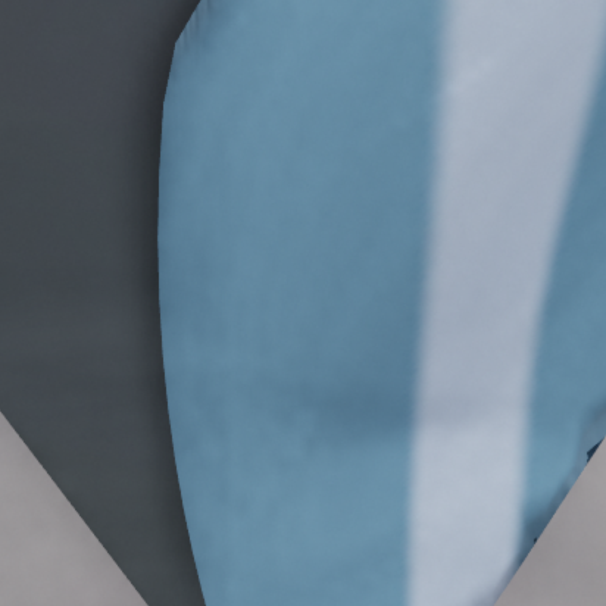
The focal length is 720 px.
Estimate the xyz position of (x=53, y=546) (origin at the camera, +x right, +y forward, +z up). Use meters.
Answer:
(-0.053, 0.157, -0.052)

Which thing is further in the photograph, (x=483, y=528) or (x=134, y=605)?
(x=134, y=605)

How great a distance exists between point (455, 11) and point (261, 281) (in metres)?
0.038

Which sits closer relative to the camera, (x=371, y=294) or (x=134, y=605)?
(x=371, y=294)

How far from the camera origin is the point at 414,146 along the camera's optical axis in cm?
7.6

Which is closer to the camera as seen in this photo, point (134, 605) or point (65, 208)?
point (65, 208)

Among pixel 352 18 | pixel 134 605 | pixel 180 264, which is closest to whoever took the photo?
pixel 352 18

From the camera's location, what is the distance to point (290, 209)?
0.082 meters

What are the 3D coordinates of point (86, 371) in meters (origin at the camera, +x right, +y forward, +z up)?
(-0.031, 0.105, -0.010)

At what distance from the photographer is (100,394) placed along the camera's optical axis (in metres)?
0.107

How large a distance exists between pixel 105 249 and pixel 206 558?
53 millimetres

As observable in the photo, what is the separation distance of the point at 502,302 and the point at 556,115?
1.05 inches

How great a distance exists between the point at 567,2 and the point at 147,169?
52mm

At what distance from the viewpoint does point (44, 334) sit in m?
0.102

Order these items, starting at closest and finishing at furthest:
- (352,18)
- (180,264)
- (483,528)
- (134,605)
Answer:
(352,18) → (180,264) → (483,528) → (134,605)

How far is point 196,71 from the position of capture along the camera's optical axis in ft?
0.260

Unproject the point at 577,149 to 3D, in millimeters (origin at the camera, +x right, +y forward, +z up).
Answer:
(31, 81, 18)

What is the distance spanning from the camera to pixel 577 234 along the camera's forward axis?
91 millimetres

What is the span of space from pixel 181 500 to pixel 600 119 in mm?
84

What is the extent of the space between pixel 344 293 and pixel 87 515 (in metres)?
0.062

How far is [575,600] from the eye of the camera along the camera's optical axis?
0.171m

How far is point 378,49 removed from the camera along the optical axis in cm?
7.1

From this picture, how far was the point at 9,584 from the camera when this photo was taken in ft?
0.531
